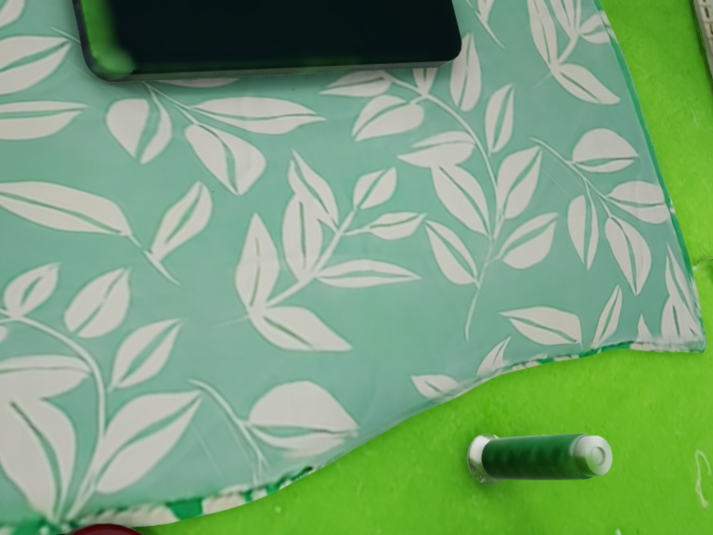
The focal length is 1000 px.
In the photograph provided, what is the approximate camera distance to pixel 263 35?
39.3 centimetres

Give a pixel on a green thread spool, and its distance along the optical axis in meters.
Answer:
(510,460), 0.408 meters

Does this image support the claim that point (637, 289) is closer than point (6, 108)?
No

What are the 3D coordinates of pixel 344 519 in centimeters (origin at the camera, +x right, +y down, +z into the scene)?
(-0.5, 9.9, 39.1)

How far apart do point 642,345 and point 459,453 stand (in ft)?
0.416

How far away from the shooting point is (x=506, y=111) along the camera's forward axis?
473mm

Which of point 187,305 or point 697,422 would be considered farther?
point 697,422

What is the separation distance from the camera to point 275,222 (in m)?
0.394

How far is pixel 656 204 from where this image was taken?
52.0 cm

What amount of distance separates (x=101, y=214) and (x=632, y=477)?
0.925 feet

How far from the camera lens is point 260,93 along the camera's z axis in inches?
15.79

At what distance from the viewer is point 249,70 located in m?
0.389

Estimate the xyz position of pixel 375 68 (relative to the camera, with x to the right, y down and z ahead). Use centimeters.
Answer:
(0.8, -8.6, 42.9)

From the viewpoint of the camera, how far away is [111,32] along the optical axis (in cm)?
35.7

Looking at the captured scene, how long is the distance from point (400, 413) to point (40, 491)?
0.149 meters

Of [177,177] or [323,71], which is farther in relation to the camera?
[323,71]

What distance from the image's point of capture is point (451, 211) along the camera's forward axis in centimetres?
44.4

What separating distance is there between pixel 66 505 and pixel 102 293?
0.073 metres
